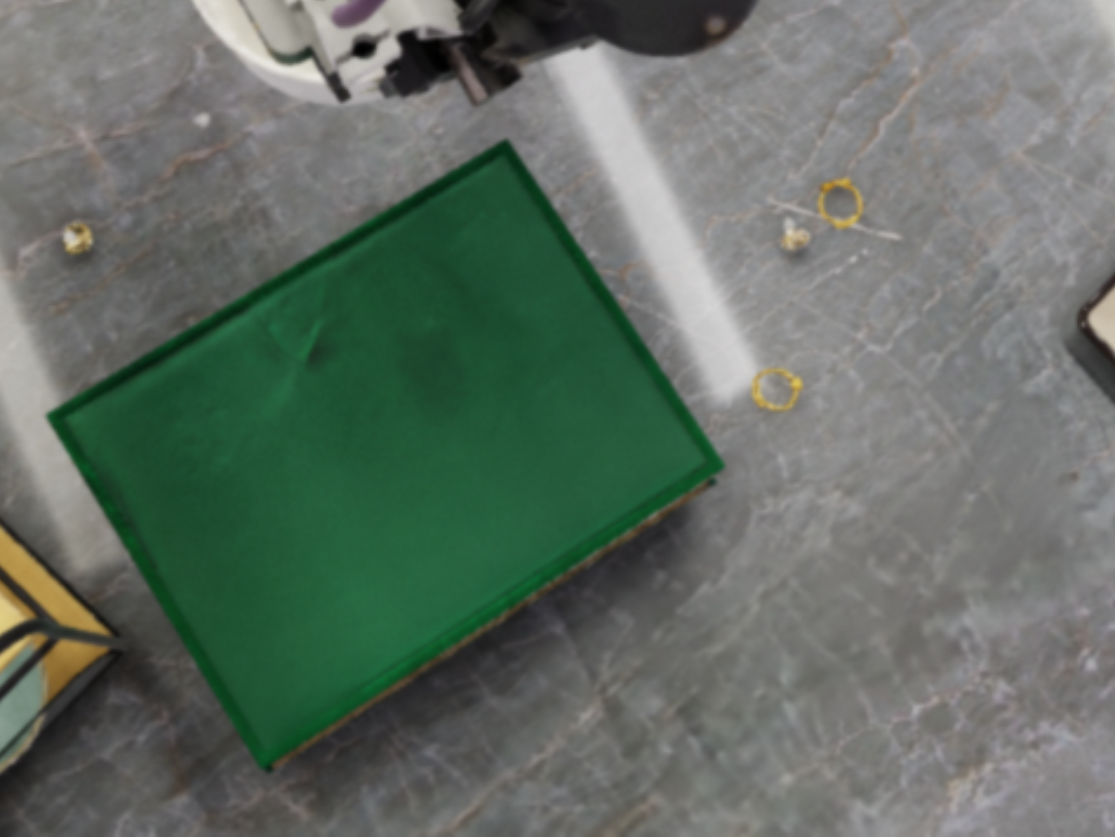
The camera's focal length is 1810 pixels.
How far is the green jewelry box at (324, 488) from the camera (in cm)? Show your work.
Real size ≈ 22.8 cm
Edge pixels: (155, 595), (618, 305)
Apparent size = √((618 - 155)² + (595 - 305)²) = 546 px
Distance from the camera = focal length × real size / apparent size = 1810 × 22.8 / 546 = 75.6 cm
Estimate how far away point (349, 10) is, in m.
0.473
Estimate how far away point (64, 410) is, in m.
0.750
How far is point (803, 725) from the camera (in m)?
0.835
